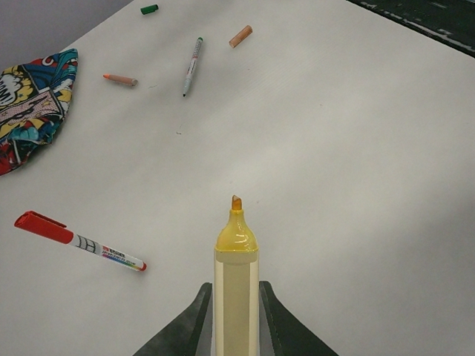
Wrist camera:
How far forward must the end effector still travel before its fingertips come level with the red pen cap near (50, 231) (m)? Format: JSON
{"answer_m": 0.056}
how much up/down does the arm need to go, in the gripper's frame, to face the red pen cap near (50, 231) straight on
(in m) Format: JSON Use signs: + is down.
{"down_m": -0.031}
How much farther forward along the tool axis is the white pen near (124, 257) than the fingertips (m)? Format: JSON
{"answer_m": 0.122}
